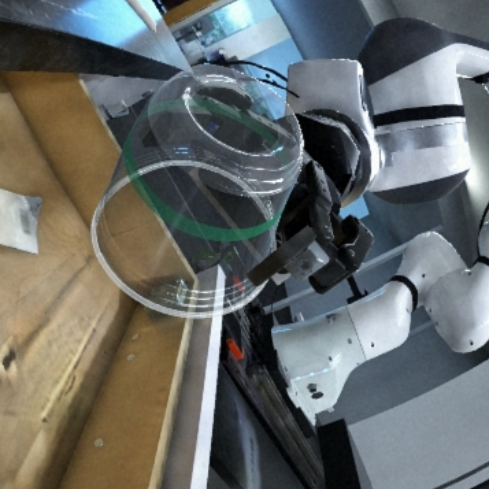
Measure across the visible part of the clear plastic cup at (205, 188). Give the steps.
Real span ≈ 10.4 cm
Edges: (154, 309), (253, 78)
Apparent span = √((253 - 154)² + (309 - 78)²) = 251 px
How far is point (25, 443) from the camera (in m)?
0.193
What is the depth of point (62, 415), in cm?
23.7
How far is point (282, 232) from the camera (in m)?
0.192
